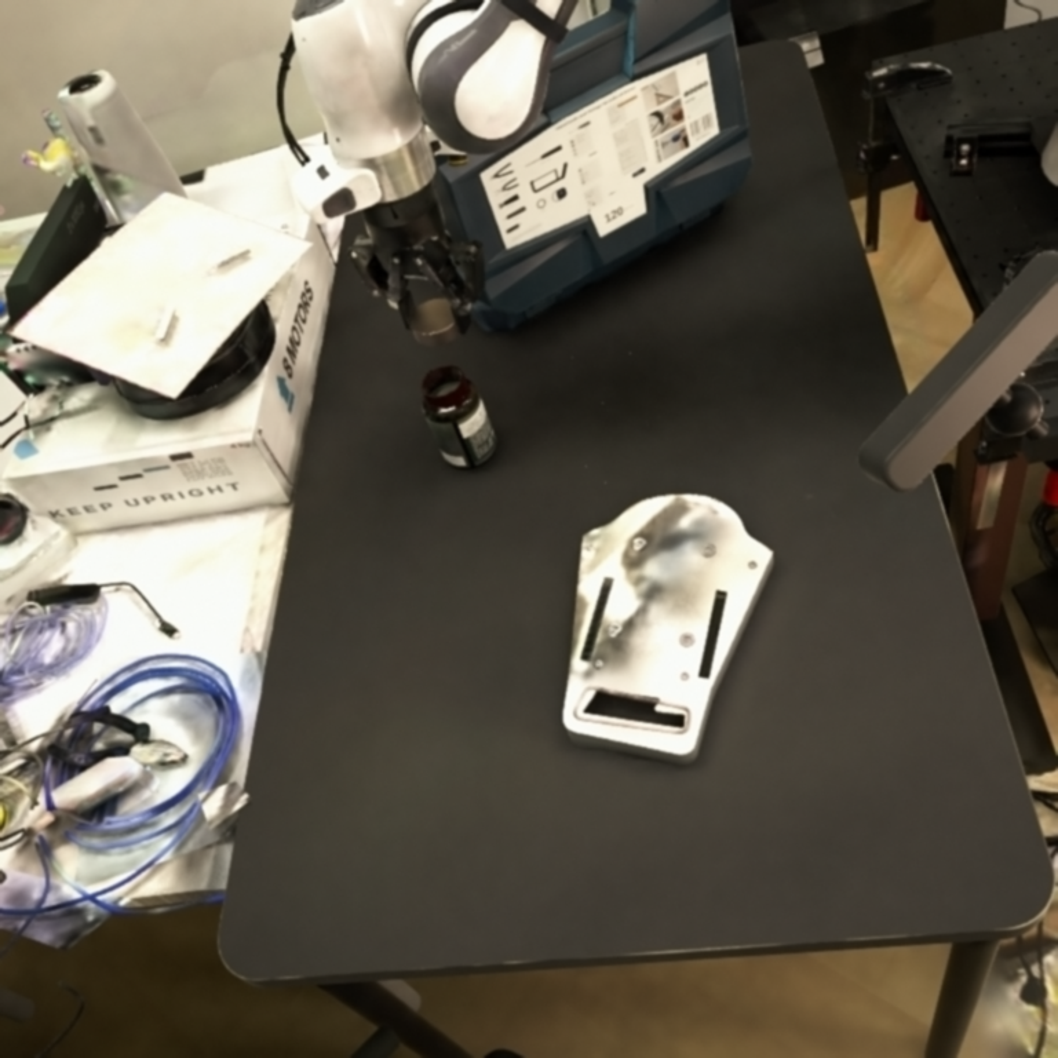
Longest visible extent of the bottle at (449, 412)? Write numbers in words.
five inches
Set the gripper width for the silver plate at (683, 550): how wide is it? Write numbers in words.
six inches
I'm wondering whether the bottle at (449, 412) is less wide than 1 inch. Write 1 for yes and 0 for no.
0
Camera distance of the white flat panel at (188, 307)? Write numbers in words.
forty-eight inches
